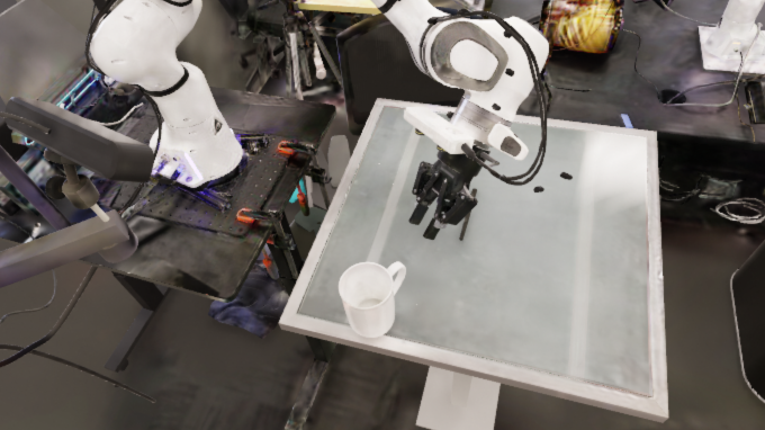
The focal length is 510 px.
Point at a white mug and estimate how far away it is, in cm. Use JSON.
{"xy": [368, 313], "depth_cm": 82.5}
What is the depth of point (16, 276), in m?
0.482
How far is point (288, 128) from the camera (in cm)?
129.8
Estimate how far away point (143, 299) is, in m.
2.099
